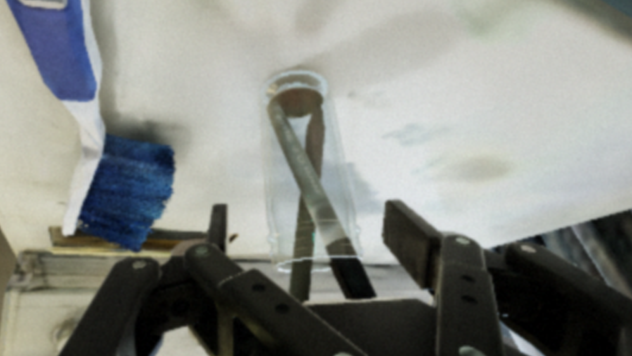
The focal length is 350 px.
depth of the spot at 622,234 about 33.6 in
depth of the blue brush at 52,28 about 4.5 in
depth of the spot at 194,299 about 4.2 in
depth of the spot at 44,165 about 9.2 in
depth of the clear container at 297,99 about 7.1 in
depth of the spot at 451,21 about 6.9 in
